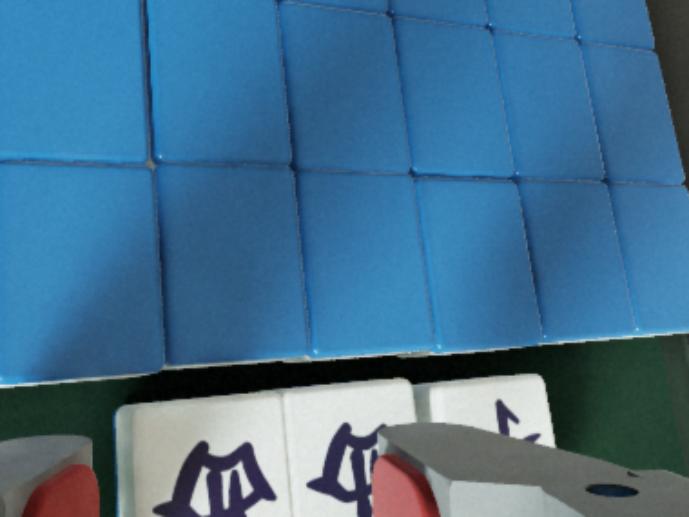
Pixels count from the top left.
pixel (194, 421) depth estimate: 151 millimetres
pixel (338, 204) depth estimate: 178 millimetres
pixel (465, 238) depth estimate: 194 millimetres
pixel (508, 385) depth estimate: 191 millimetres
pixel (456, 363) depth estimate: 212 millimetres
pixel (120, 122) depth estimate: 155 millimetres
